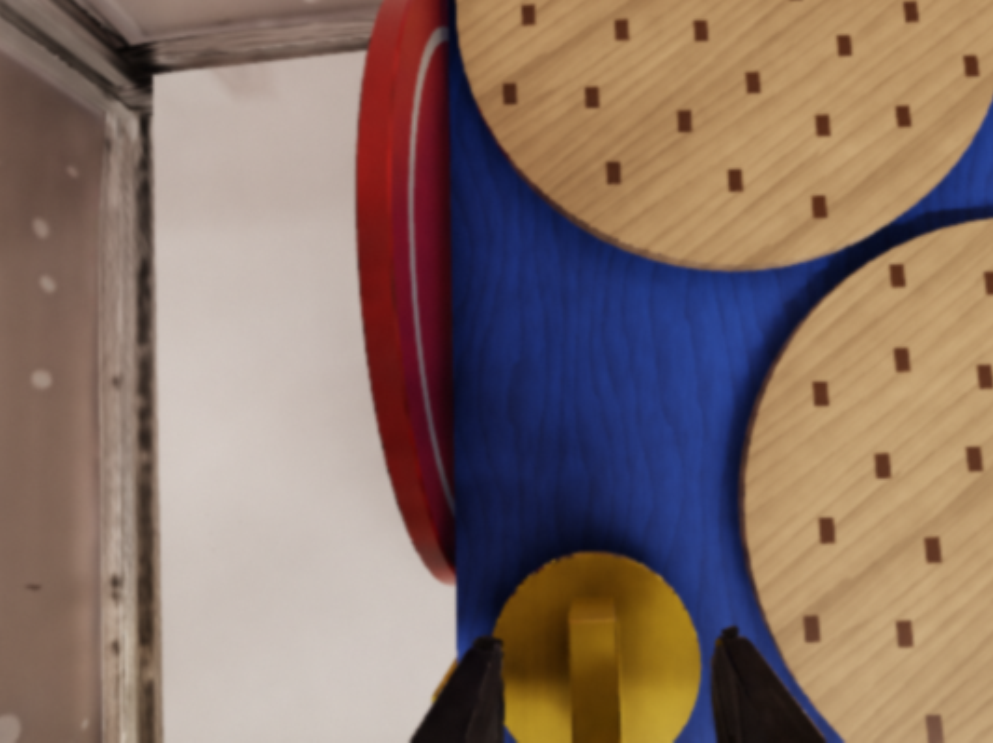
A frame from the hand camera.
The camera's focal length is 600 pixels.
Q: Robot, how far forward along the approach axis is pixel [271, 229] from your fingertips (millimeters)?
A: Around 239mm
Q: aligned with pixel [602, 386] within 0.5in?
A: No
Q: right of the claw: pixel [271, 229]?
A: No
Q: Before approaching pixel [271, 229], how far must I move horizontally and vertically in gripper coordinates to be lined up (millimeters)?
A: 161mm to the left, then 13mm up
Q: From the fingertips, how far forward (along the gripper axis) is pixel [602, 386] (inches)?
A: Around 2in
